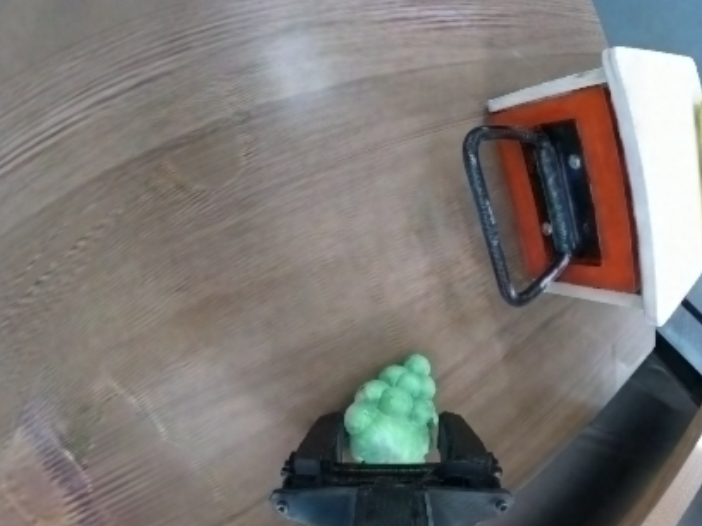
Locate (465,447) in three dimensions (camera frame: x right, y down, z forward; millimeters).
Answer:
(49, 81, 151)

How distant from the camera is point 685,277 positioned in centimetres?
17.5

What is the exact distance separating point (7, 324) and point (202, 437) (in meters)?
0.117

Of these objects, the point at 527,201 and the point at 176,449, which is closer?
the point at 176,449

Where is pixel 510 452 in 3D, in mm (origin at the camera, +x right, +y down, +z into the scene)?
(128, 154, 270)

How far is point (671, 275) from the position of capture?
164mm

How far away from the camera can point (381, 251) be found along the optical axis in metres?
0.210

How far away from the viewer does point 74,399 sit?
0.495 ft

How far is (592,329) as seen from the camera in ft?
0.984

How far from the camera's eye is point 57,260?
0.479ft

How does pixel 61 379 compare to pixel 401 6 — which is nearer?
pixel 61 379

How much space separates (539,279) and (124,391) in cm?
23.0

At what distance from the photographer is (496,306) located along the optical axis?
247mm

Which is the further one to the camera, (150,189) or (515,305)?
(515,305)

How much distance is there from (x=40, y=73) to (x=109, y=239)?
0.312 ft

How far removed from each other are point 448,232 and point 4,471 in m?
0.298

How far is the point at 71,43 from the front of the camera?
0.448ft
